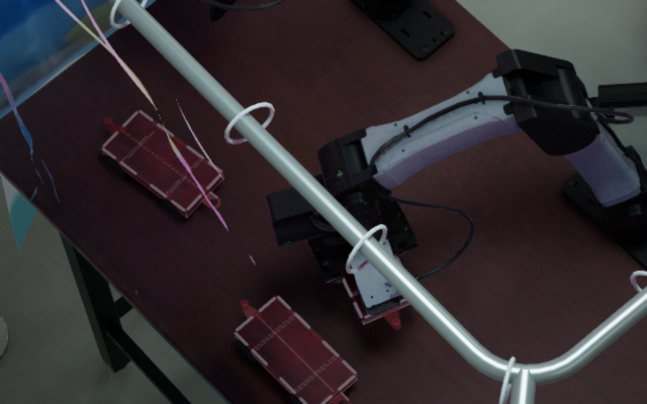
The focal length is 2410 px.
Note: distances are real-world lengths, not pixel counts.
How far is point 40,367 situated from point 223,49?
83.2cm

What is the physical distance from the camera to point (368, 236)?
6.720 feet

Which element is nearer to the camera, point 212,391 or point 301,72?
point 301,72

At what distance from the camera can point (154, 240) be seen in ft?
10.178

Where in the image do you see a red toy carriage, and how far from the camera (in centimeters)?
(326, 368), 296.2 centimeters

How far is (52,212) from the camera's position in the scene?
312.8 cm

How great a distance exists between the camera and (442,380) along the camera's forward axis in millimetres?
2995

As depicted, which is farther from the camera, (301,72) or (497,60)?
(301,72)

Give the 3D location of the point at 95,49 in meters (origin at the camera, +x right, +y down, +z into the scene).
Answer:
(-0.305, -0.204, 3.235)

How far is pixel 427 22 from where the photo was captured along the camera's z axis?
3.216 m

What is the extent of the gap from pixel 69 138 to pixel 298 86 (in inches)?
12.21

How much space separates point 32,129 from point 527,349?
718mm

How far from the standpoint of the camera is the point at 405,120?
2728mm

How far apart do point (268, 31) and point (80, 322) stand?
2.708ft

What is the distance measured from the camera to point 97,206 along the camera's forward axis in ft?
10.265

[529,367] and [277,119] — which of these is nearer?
[529,367]

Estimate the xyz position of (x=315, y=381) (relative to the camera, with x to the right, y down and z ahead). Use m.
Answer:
(-0.009, 0.220, 2.955)

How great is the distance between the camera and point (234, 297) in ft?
10.041
